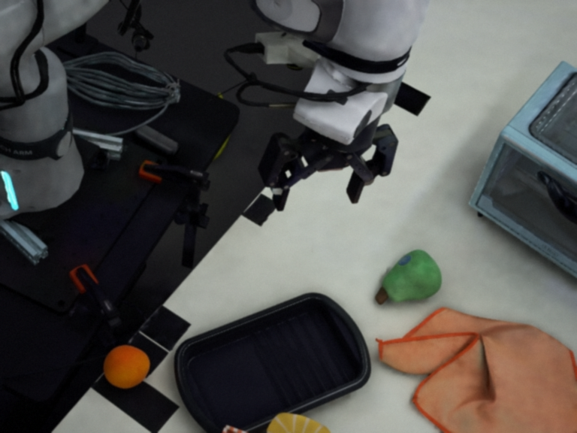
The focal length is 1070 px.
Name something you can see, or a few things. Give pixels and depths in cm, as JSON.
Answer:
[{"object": "green plush toy", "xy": [415, 272], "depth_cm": 147.3}, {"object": "black oven tray", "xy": [239, 378], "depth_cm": 141.4}, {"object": "light blue toaster oven", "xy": [528, 169], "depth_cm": 145.6}]

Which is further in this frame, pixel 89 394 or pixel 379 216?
pixel 379 216

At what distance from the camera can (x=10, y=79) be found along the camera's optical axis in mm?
1233

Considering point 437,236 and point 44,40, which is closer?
point 44,40

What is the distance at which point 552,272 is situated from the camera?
157.3 cm

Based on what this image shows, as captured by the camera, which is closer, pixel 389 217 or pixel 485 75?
pixel 389 217

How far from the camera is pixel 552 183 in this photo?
4.656 feet

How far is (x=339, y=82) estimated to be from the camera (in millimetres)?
1046

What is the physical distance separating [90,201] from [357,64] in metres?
0.671

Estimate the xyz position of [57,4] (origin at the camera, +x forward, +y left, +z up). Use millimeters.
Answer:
(1257, 271, 248)

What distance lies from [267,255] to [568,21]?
2.410 ft

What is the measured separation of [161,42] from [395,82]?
180.6 cm

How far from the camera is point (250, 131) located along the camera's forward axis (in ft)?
8.704

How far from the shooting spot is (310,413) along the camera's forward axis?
4.600 feet

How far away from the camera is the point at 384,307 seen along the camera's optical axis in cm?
150.4

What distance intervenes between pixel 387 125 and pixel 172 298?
0.450 m

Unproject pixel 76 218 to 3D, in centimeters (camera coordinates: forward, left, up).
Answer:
(156.0, 30.8, -0.3)

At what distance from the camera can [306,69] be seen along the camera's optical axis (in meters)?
2.788
